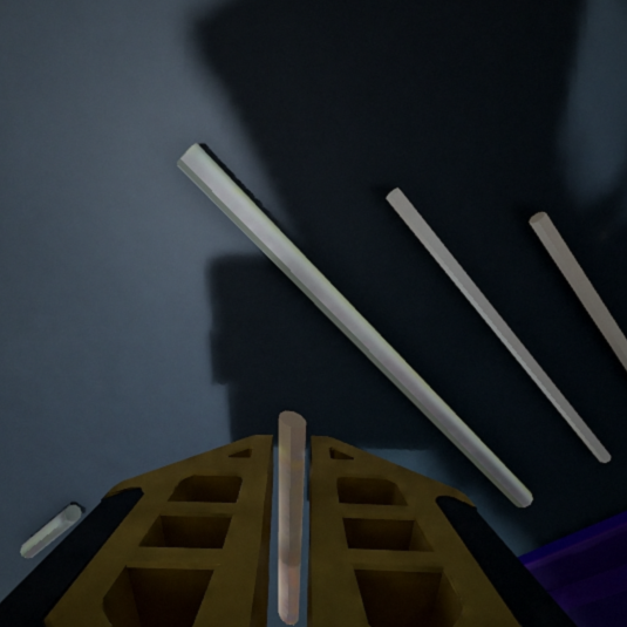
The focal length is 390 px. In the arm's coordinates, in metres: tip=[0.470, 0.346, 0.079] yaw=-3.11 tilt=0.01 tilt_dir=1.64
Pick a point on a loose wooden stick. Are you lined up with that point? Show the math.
Loose wooden stick: at (395, 372)
Spot straight below the gripper: (294, 365)
Error right in the image ≈ 0.030 m
Error up in the image ≈ 0.003 m
Image right, in the arm's axes = (cos(yaw), sin(yaw)) = (cos(-3.11), sin(-3.11)) = (-1.000, -0.032)
Image up, in the arm's axes = (-sin(yaw), cos(yaw)) = (0.032, -1.000)
Move = error right × image right + error up × image up = 0.030 × (-1.000, -0.032) + 0.003 × (0.032, -1.000) = (-0.030, -0.004) m
Target = tip + move = (0.470, 0.346) + (-0.030, -0.004) = (0.440, 0.342) m
Distance to move = √((-0.030)² + (-0.004)²) = 0.030 m
Lined up (within 0.02 m)? 0.030 ≥ 0.02, so no
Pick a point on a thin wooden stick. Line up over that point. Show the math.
Thin wooden stick: at (456, 272)
Spot straight below the gripper: (294, 365)
Error right in the image ≈ 0.043 m
Error up in the image ≈ 0.035 m
Image right, in the arm's axes = (cos(yaw), sin(yaw)) = (cos(-3.11), sin(-3.11)) = (-1.000, -0.032)
Image up, in the arm's axes = (-sin(yaw), cos(yaw)) = (0.032, -1.000)
Move = error right × image right + error up × image up = 0.043 × (-1.000, -0.032) + 0.035 × (0.032, -1.000) = (-0.042, -0.036) m
Target = tip + move = (0.470, 0.346) + (-0.042, -0.036) = (0.428, 0.310) m
Distance to move = √((-0.042)² + (-0.036)²) = 0.055 m
Lined up before the move (within 0.02 m)? 0.055 ≥ 0.02, so no
